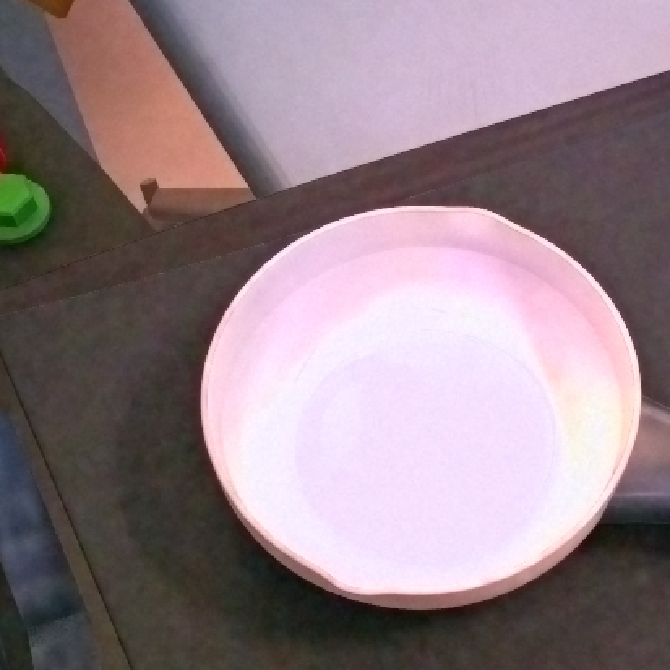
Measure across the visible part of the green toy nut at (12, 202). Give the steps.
Real span ≈ 2.6 cm
Edge pixels: (7, 242), (17, 175)
Span in pixels = sqrt((17 - 7)^2 + (242 - 175)^2) = 68 px
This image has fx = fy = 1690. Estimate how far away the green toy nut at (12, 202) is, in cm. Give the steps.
Depth = focal length * real span / span in pixels = 1690 * 2.6 / 68 = 64.6 cm
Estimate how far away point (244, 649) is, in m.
0.448
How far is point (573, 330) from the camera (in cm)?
48.3
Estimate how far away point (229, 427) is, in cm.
46.1
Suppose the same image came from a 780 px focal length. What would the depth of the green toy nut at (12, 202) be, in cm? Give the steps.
Depth = focal length * real span / span in pixels = 780 * 2.6 / 68 = 29.8 cm
